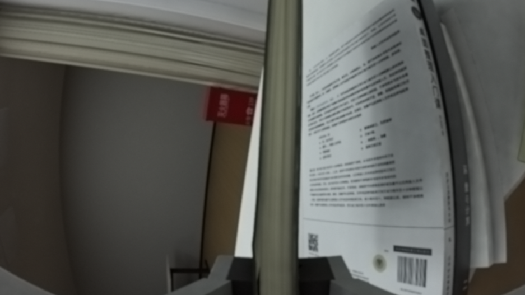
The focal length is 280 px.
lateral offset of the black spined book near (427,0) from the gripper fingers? 13.1 centimetres to the right
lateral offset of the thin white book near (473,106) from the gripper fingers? 15.8 centimetres to the right
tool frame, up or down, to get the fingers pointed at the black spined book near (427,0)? up
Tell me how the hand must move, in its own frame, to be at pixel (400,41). 9.8 centimetres to the right, then 11.6 centimetres up, then 11.8 centimetres forward
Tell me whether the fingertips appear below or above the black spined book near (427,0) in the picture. below
